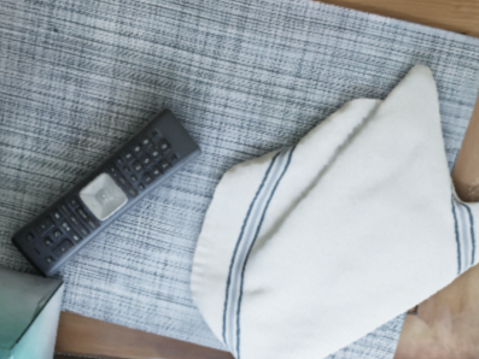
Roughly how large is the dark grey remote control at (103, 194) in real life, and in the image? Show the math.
Real span: about 18.6 cm
Edge pixels: (25, 258), (185, 128)
Span in pixels = sqrt((185 - 25)^2 + (258 - 128)^2) = 206 px
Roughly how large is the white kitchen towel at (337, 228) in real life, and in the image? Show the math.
Real span: about 25.7 cm
Edge pixels: (197, 307), (448, 167)
Span in pixels = sqrt((448 - 197)^2 + (307 - 167)^2) = 287 px
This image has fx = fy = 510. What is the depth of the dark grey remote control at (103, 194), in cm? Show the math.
Depth = focal length * real span / span in pixels = 510 * 18.6 / 206 = 46.0 cm
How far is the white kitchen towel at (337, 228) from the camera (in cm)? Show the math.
Depth = focal length * real span / span in pixels = 510 * 25.7 / 287 = 45.7 cm
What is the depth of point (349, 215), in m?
0.455
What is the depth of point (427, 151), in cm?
44.2
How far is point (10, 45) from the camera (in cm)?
45.5
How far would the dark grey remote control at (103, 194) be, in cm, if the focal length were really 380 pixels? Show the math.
Depth = focal length * real span / span in pixels = 380 * 18.6 / 206 = 34.3 cm
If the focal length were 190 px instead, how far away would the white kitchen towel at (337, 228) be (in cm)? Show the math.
Depth = focal length * real span / span in pixels = 190 * 25.7 / 287 = 17.0 cm
